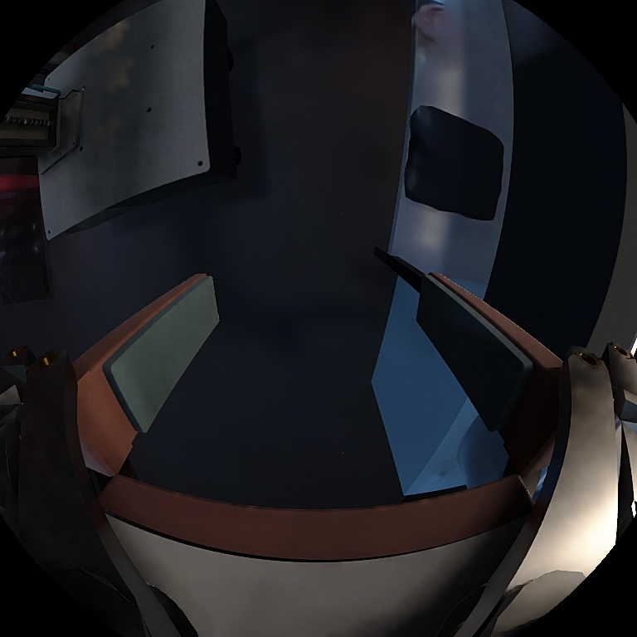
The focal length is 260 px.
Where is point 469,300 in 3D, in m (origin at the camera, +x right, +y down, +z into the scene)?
(0.043, -0.005, 0.065)

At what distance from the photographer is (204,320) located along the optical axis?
8.4 centimetres

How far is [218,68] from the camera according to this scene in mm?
362

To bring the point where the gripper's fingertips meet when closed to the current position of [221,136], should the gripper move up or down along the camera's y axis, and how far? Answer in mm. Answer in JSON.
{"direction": "up", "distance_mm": 386}

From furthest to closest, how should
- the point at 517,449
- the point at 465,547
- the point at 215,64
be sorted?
the point at 215,64 → the point at 517,449 → the point at 465,547

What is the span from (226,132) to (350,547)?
672 mm

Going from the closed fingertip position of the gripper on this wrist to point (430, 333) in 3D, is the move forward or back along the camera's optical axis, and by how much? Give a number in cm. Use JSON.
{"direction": "back", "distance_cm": 2.3}

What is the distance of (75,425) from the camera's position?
0.021m

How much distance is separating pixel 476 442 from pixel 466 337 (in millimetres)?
549

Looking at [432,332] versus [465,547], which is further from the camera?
[432,332]

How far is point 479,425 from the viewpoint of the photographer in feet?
1.457

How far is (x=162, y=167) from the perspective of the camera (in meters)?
0.382

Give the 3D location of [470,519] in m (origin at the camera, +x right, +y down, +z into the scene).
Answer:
(0.014, 0.018, 0.016)

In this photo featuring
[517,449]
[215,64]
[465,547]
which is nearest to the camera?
[465,547]

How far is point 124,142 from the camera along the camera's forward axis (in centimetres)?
34.3

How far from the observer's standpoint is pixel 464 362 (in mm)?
61

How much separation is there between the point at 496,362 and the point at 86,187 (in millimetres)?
738

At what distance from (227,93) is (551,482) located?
0.770 meters

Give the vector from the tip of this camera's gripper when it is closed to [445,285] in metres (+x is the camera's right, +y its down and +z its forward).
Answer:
(0.043, 0.003, -0.030)

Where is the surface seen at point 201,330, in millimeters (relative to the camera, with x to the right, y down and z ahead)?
(-40, 4, 81)

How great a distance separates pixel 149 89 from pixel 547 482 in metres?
0.681

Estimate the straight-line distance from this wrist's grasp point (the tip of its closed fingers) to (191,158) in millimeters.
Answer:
466

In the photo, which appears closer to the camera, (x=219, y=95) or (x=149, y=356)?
(x=149, y=356)

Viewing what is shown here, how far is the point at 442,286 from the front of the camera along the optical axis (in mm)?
78

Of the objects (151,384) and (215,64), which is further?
(215,64)

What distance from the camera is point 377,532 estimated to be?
0.016 meters

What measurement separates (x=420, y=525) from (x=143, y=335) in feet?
0.200
